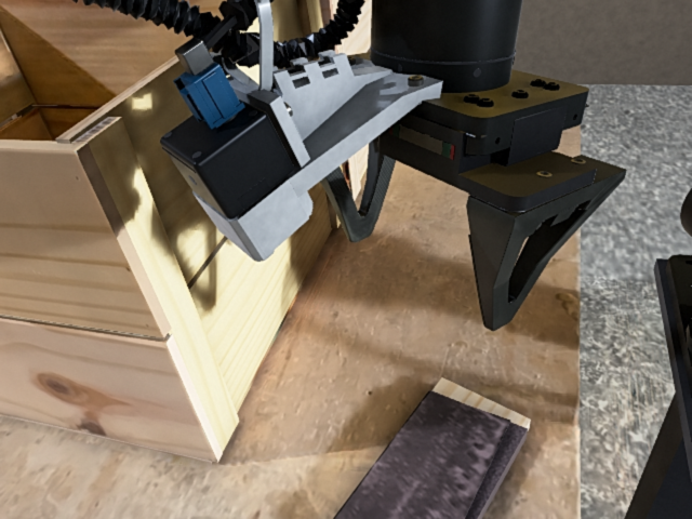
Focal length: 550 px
When the dark grey block @ column 442, row 477 and pixel column 627, row 335 are compared by camera distance, the farther is pixel column 627, row 335.
Between the dark grey block @ column 442, row 477 and pixel column 480, row 373, the distance is 9.6 cm.
Pixel column 642, row 331 appears at a camera distance of 138.6 cm.
The distance of pixel column 642, row 331 from pixel column 300, row 389 is about 125.4 cm.
Ranking pixel column 26, row 24 and pixel column 340, row 159 by depth, the farther comes out as pixel column 26, row 24.
The estimated depth of pixel column 480, row 373 from the camera is 40.0 cm.
Judging by eye, pixel column 519, row 178 is 18.7 cm from the camera.
The camera sees pixel column 300, row 389 at a depth of 40.7 cm.
